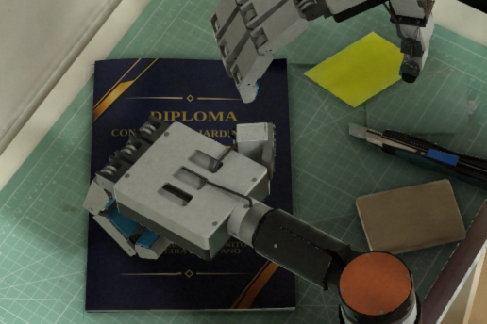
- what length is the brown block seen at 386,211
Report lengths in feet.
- Roughly 0.3 feet
